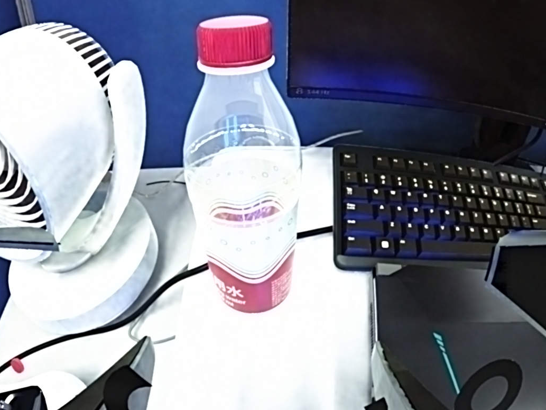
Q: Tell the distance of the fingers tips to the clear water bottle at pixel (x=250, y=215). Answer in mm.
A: 68 mm, roughly.
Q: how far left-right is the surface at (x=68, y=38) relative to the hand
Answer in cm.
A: Should be 17.5 cm left.
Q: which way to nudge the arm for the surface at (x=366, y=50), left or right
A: Should be right.
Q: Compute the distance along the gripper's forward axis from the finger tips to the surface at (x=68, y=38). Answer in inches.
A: The surface at (x=68, y=38): 6.8 in.
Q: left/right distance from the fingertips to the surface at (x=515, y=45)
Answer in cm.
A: 22.5 cm right, approximately.
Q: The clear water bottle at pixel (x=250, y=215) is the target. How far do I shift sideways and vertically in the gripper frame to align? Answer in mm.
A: It's 7 mm left and 29 mm up in the gripper's frame.
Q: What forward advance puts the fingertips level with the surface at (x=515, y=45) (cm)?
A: 18.2 cm more.
